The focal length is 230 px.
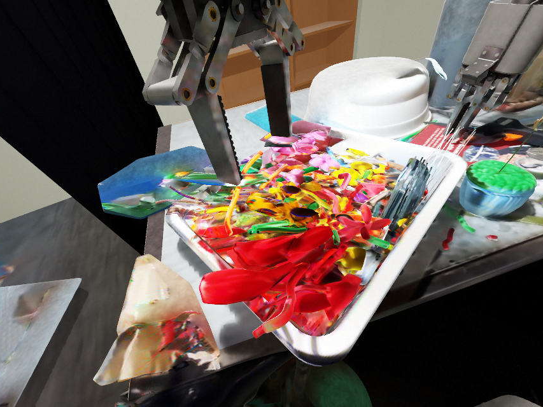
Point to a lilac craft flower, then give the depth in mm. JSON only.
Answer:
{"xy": [327, 164], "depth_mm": 311}

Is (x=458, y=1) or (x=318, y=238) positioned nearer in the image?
(x=318, y=238)

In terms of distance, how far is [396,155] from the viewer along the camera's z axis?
0.412 metres

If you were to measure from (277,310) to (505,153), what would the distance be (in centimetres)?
52.7

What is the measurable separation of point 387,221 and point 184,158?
44.0 centimetres

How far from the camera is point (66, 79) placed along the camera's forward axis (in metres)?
0.598

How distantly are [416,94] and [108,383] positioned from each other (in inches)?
28.67

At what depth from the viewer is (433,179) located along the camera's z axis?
0.387m

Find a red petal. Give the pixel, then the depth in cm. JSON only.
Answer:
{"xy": [316, 233], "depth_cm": 24.6}

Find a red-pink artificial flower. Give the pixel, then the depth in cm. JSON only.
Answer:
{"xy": [344, 233], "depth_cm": 25.4}

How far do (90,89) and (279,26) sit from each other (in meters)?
0.782

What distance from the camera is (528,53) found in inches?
13.77

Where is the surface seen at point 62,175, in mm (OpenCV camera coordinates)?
(-463, -62, 470)

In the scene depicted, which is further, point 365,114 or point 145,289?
point 365,114

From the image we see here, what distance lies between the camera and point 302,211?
254mm

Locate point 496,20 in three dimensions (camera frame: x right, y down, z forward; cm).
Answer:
(33.3, -27.3, 35.9)

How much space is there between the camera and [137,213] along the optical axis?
45.0cm

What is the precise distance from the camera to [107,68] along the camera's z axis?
3.020 feet

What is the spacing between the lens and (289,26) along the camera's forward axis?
17.3 cm

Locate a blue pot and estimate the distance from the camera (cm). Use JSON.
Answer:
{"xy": [502, 200], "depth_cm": 32.6}

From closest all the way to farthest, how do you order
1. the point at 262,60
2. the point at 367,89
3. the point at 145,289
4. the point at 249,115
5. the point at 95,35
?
1. the point at 262,60
2. the point at 145,289
3. the point at 367,89
4. the point at 249,115
5. the point at 95,35

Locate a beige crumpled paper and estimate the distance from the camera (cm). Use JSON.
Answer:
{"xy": [137, 345], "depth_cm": 27.1}
